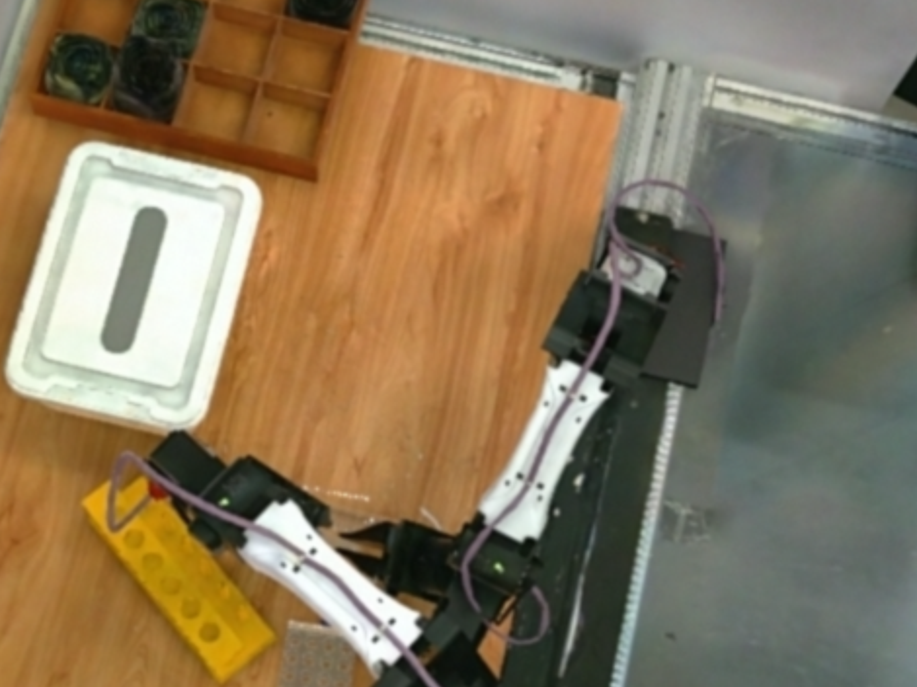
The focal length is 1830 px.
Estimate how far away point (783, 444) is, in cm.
206.9
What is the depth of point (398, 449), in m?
2.058
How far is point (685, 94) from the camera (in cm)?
218.6
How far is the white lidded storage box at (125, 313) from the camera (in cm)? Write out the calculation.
Real span: about 29.0 cm
Edges: (99, 411), (167, 158)
Apparent span = sqrt((167 - 99)^2 + (411 - 158)^2) = 262 px
Depth = focal length * real span / apparent span = 1830 * 29.0 / 262 = 202.6 cm
